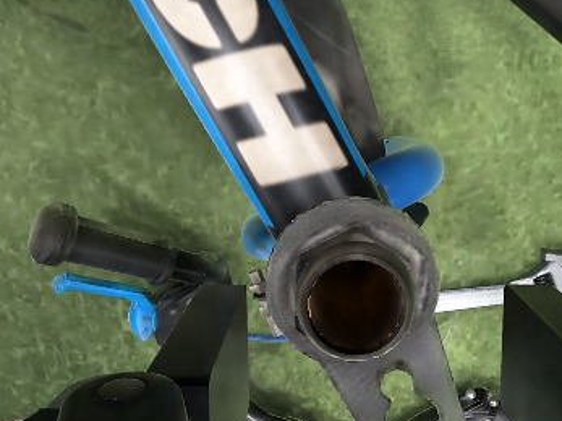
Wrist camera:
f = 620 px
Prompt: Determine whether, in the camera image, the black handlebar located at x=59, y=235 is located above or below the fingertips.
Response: above

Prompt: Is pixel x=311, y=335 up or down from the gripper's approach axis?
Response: down

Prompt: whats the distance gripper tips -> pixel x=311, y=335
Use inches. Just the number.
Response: 1.5

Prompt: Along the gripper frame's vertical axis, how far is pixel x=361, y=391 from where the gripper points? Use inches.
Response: down 1.3

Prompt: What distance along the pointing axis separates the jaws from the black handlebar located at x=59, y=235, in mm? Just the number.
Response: 272

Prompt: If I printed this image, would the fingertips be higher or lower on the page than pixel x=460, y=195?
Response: lower

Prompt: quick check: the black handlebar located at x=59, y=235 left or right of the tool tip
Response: left

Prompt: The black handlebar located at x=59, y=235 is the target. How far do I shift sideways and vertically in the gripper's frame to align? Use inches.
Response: left 6.8, down 1.5

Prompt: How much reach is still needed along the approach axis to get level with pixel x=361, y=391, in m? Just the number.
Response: 0.053

